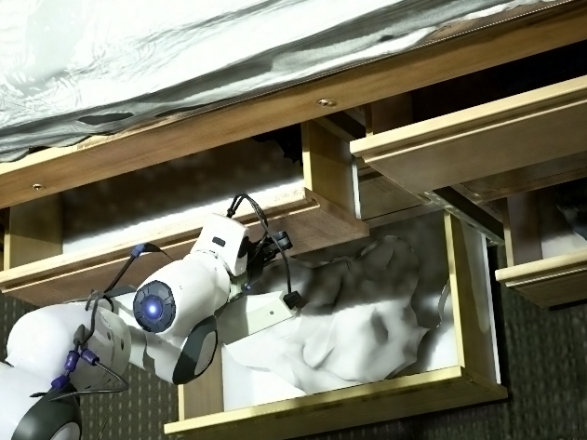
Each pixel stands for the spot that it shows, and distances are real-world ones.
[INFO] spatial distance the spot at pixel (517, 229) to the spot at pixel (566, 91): 66 cm
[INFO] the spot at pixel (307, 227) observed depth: 237 cm
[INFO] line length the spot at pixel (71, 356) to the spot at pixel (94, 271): 68 cm
